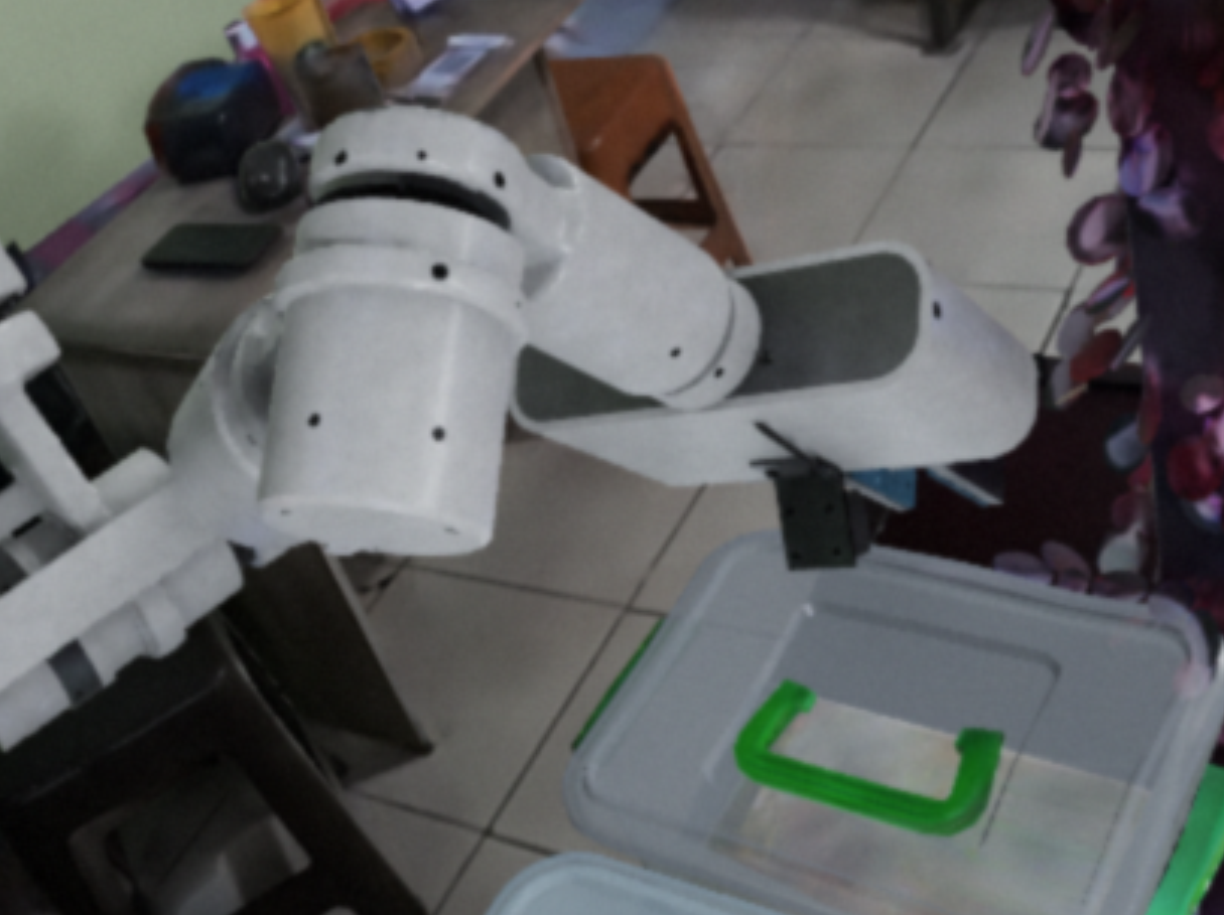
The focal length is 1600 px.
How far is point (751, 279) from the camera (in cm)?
52.0
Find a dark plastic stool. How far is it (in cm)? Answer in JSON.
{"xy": [101, 771], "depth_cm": 163.5}
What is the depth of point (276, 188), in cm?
191.5
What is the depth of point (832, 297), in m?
0.498
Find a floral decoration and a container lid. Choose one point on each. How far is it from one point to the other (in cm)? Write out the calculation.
Floral decoration: at (1143, 176), depth ≈ 55.6 cm
Container lid: at (1029, 868), depth ≈ 59.8 cm
Gap in the image plane ≈ 25.3 cm
Depth gap = 59.8 − 55.6 = 4.2 cm
Distance = √(gap in the image plane² + depth gap²) = √(25.3² + 4.2²) = 25.6 cm
